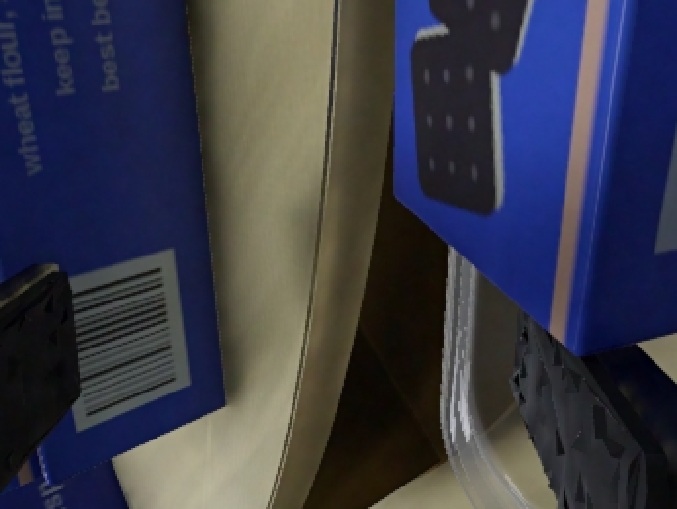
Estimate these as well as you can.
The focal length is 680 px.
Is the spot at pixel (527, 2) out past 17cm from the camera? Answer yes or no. no
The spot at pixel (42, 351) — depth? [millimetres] 102
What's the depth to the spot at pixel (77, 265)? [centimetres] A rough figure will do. 15
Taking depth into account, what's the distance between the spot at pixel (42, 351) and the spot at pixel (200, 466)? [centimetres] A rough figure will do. 14
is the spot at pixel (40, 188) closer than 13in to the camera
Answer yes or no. yes
